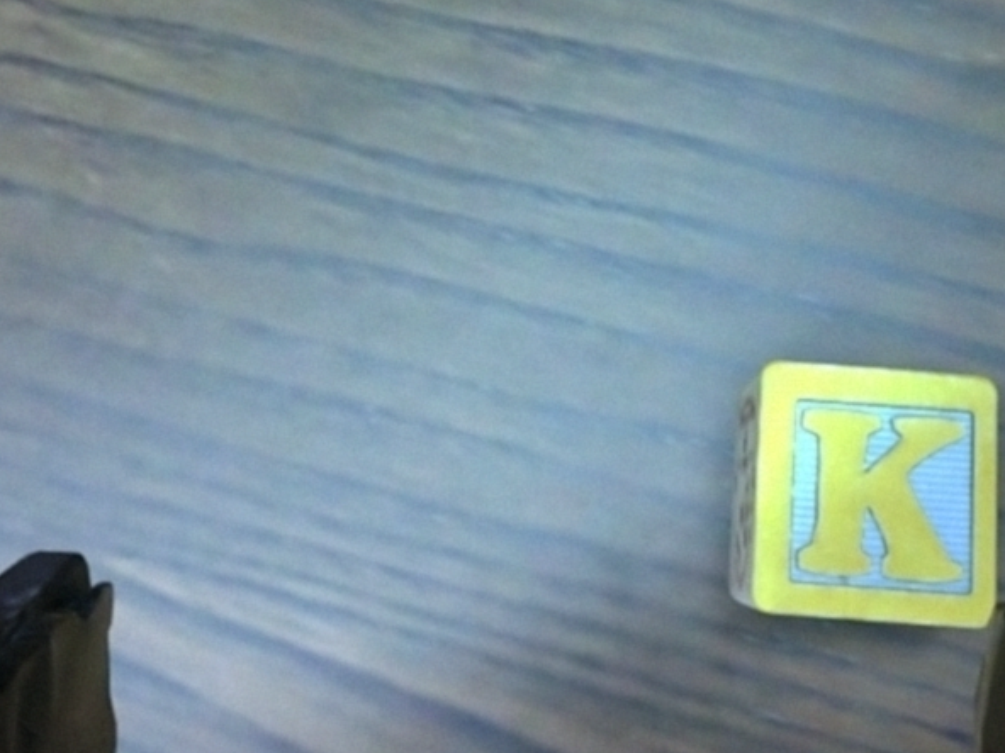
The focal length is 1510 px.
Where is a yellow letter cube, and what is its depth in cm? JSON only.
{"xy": [827, 518], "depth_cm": 18.3}
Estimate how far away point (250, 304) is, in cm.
21.9
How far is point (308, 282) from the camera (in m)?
0.220
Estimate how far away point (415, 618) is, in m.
0.209
